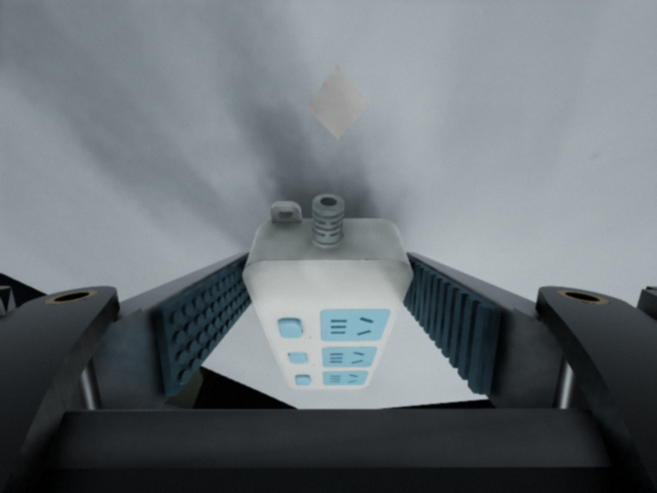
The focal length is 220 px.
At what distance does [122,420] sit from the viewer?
2.1 cm

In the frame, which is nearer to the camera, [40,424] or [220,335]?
[40,424]

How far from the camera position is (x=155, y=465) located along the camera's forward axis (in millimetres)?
19

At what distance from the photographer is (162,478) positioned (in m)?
0.02

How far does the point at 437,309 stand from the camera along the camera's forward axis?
0.234 ft

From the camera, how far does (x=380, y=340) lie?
126 mm

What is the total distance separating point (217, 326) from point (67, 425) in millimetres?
50

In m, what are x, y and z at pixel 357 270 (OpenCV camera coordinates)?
(0.011, 0.009, 0.084)

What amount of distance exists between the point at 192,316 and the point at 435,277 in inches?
2.85

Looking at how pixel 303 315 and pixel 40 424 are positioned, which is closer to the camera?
pixel 40 424

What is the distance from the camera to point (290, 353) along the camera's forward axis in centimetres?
13.8

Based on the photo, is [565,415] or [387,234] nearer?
[565,415]

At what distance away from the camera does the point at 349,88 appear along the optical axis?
6.5 centimetres

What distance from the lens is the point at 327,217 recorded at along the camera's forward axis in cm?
7.8

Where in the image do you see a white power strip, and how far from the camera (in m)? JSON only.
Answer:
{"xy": [334, 310], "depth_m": 0.103}

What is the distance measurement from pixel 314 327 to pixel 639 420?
0.11m

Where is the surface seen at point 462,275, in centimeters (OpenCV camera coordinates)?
(4.3, 0.9, 7.0)

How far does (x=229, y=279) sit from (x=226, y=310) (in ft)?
0.04
